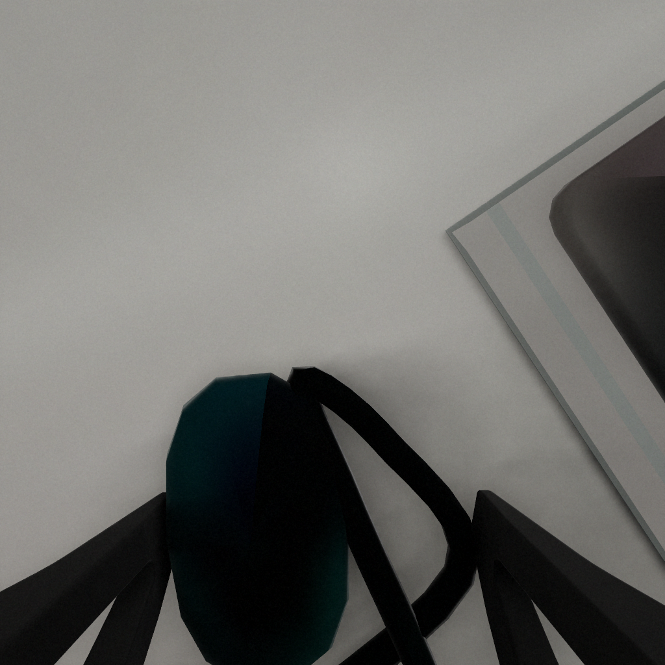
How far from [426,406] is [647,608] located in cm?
7.5

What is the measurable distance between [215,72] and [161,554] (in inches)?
4.99

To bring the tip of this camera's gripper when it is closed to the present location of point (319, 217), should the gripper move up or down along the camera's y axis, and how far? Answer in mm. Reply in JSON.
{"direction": "up", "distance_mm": 77}

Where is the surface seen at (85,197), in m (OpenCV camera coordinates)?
(-0.071, -0.039, 0.126)

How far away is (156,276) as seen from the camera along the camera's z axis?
12.7 cm

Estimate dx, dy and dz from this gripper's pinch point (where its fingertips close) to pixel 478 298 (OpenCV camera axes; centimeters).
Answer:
(4.5, -5.3, 2.3)

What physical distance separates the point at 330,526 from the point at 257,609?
0.075 ft

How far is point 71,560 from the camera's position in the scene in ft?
0.237

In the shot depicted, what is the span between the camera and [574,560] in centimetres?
7.0

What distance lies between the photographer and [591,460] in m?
0.132

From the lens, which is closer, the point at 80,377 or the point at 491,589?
the point at 491,589

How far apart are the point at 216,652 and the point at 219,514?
0.031 metres

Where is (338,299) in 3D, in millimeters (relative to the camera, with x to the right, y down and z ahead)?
(2, -10, 128)

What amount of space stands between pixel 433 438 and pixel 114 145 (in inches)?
4.97

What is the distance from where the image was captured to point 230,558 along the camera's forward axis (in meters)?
0.092

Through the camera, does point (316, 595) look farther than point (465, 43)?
No

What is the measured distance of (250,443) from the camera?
9.3cm

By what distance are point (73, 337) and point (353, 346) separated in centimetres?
8.2

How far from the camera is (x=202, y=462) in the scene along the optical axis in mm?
93

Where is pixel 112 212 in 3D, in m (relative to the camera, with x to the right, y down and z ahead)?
(-0.064, -0.035, 0.126)

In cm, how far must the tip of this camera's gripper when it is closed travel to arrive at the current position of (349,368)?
4.1

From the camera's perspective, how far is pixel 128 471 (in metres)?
0.130

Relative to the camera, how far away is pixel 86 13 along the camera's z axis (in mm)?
124

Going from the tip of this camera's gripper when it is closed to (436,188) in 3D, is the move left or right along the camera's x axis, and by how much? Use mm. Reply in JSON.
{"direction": "right", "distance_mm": 32}

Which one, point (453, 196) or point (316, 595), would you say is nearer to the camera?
point (316, 595)
